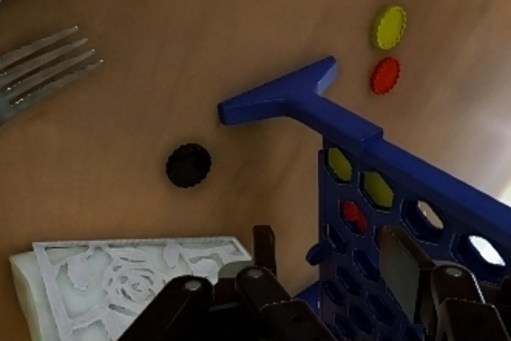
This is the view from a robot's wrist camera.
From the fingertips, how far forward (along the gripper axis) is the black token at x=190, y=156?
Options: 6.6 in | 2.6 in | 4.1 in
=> 4.1 in
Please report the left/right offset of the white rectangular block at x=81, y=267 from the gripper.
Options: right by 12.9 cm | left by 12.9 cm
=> left by 12.9 cm
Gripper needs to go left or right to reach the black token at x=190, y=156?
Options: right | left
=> left
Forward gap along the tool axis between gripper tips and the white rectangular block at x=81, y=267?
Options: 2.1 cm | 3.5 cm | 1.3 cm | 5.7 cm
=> 5.7 cm
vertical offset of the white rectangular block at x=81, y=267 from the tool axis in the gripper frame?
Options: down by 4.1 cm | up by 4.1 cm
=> down by 4.1 cm
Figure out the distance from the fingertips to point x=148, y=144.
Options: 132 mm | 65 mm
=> 132 mm
